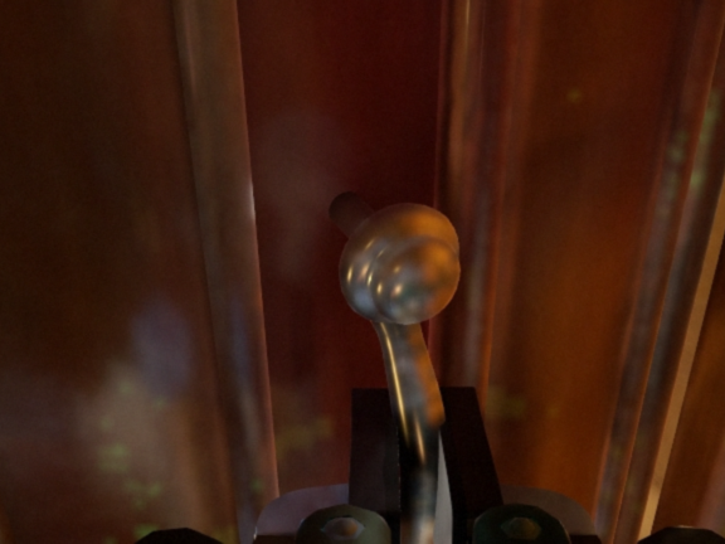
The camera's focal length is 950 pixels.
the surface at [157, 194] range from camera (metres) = 0.124
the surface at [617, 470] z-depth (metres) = 0.214
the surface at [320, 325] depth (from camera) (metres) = 0.163
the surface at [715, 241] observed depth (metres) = 0.348
